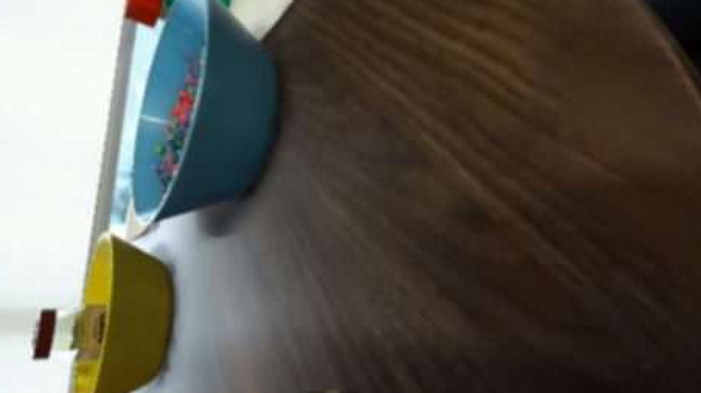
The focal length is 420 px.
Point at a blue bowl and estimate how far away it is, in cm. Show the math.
Location: (240, 132)
Edge pixels: (188, 212), (229, 9)
Apparent size = √((229 - 188)² + (212 - 9)²) = 207 px
Real size ≈ 13.3 cm
Distance = focal length × real size / apparent size = 420 × 13.3 / 207 = 27.0 cm
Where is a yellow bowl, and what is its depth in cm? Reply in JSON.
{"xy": [146, 283], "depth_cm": 39.0}
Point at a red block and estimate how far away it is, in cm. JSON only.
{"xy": [140, 2], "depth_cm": 40.1}
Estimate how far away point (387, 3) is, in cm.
21.1
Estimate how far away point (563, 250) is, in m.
0.123
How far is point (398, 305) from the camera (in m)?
0.172
